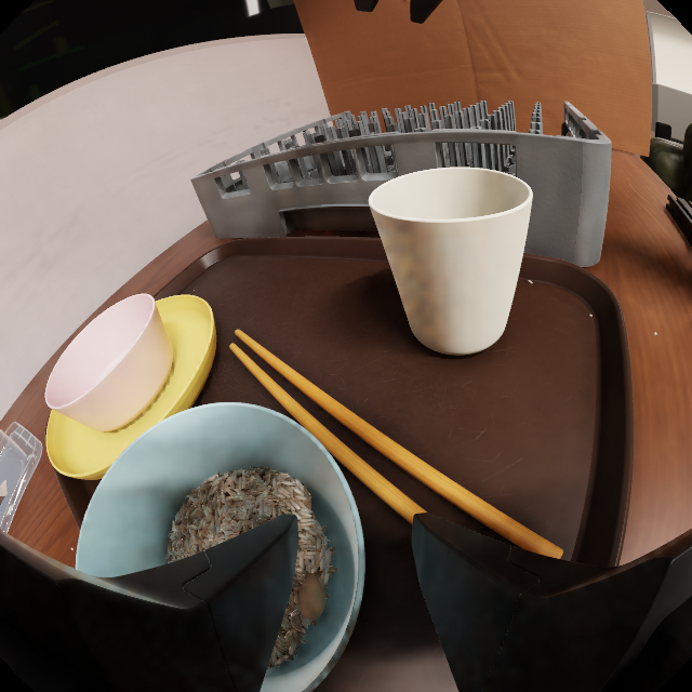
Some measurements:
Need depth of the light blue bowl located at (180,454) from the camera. approx. 5.0 inches
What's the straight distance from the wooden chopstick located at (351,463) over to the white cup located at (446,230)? approx. 4.0 inches
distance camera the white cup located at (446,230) approx. 4.2 inches
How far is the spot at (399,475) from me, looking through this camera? approx. 5.2 inches
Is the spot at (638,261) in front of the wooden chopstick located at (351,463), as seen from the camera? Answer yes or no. no
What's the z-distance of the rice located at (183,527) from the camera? approx. 4.8 inches
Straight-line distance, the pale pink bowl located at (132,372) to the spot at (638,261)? approx. 15.6 inches
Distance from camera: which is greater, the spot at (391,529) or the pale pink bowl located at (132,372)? the pale pink bowl located at (132,372)
